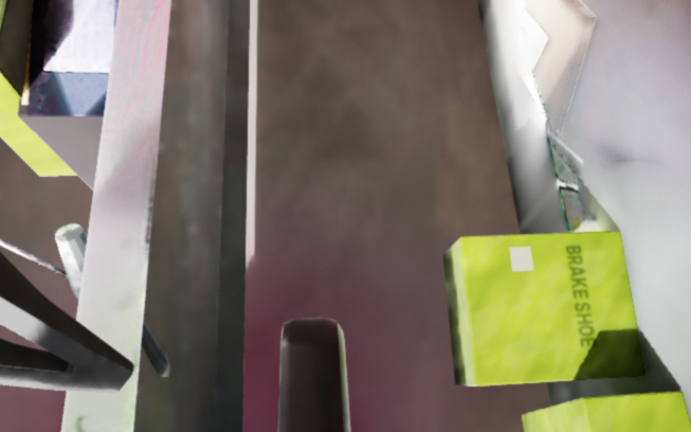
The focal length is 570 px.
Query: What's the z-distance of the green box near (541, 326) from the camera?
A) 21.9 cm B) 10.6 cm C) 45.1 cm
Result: C) 45.1 cm
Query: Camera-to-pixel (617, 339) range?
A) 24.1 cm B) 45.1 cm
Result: B) 45.1 cm
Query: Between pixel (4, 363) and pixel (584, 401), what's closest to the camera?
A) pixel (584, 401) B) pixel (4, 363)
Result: B) pixel (4, 363)
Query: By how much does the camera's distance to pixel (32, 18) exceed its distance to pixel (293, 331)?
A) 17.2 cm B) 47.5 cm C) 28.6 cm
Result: C) 28.6 cm
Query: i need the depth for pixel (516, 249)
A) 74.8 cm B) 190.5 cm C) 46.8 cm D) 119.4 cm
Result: C) 46.8 cm
